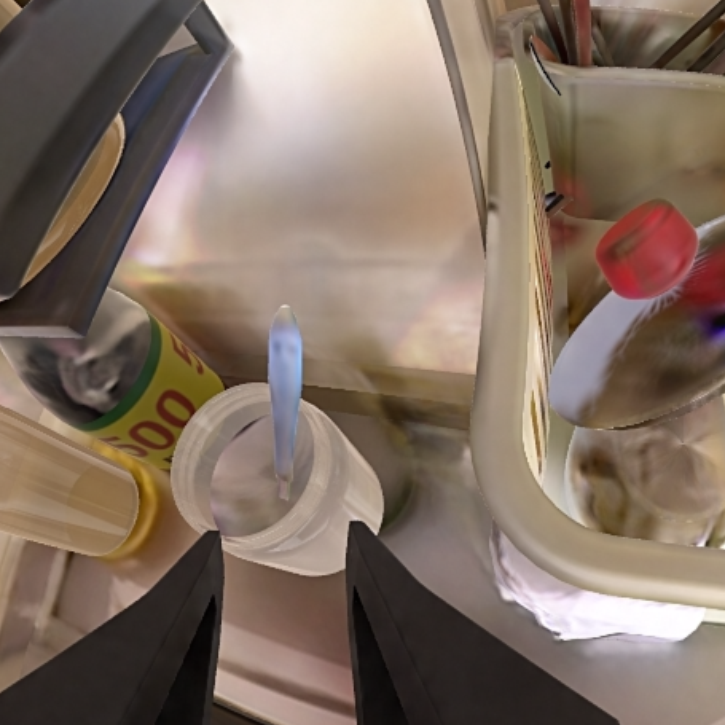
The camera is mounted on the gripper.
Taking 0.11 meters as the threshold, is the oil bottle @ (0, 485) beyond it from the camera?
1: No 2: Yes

2

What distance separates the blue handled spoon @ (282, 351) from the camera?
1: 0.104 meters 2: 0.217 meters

2

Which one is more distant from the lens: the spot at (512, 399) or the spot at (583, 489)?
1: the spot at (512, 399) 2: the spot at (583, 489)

2

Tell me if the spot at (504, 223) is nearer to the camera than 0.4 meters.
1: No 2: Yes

2

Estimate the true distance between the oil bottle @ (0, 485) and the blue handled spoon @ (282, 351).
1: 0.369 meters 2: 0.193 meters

2

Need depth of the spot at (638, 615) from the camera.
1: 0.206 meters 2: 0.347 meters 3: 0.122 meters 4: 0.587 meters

1

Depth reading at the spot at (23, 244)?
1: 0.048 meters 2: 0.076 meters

2

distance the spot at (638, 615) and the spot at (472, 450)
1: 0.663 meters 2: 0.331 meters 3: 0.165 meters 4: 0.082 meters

3

